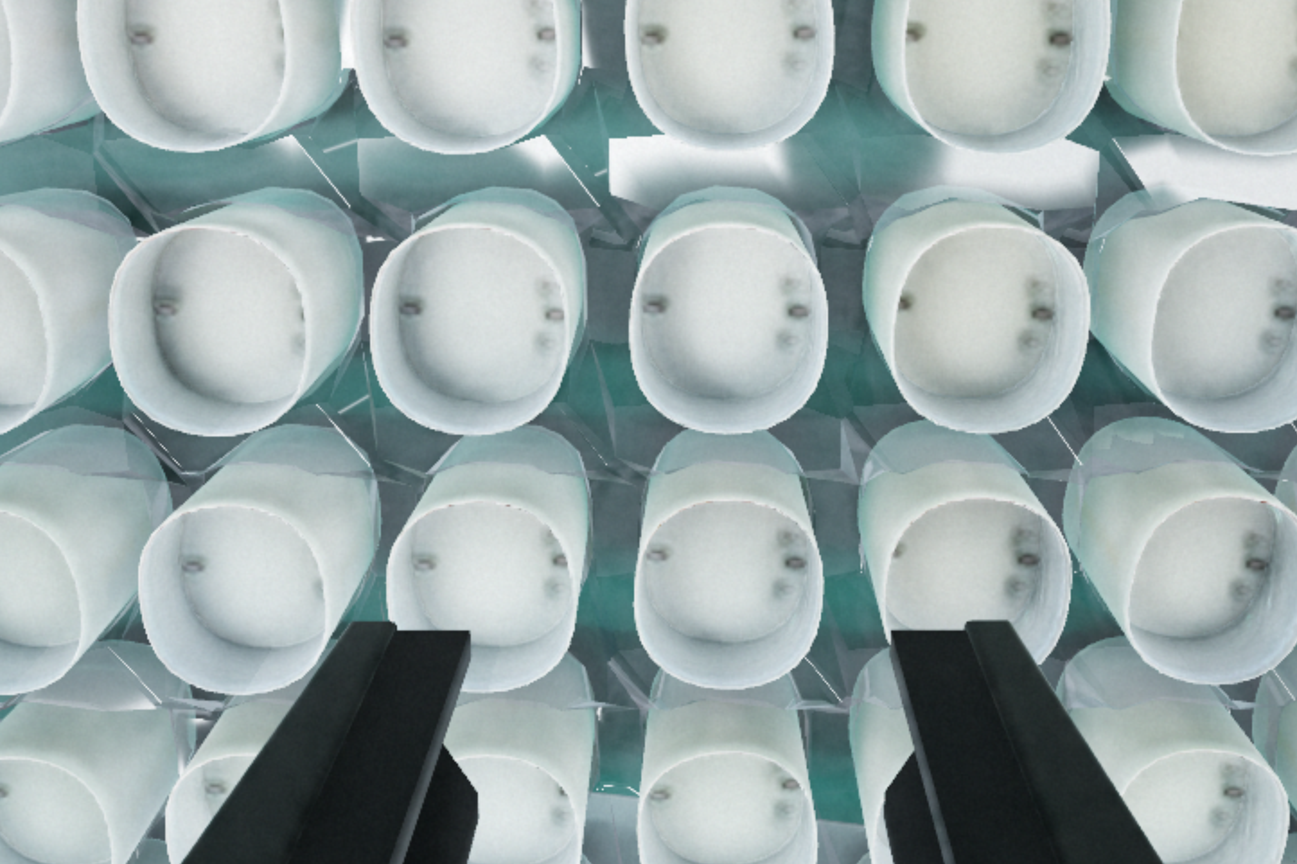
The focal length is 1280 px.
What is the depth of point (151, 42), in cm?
17.8
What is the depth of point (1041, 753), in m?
0.106
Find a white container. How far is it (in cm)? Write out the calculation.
Position in the image: (748, 627)
Edges: (635, 576), (822, 576)
Apparent size = 822 - 635 = 187 px
Actual size ≈ 2.8 cm
Depth = focal length × actual size / apparent size = 1280 × 2.8 / 187 = 19.2 cm
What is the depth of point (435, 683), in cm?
11.8
